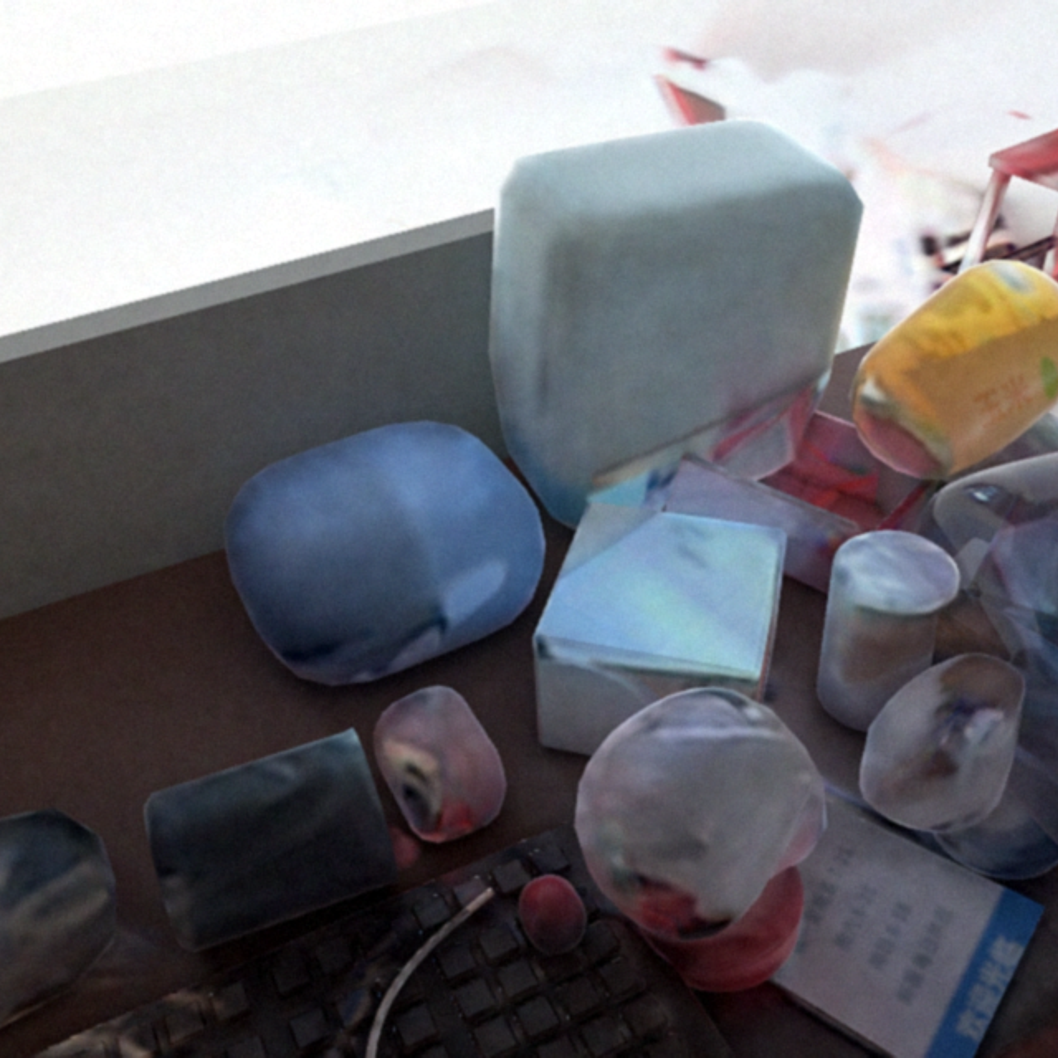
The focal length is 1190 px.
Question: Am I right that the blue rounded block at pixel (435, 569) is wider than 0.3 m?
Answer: No.

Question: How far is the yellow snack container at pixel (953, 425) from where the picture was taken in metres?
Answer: 0.653 m.

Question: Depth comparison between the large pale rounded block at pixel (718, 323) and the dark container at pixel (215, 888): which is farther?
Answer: The large pale rounded block.

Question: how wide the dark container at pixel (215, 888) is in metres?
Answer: 0.095 m.

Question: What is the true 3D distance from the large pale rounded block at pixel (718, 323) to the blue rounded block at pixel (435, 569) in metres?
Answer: 0.206 m.

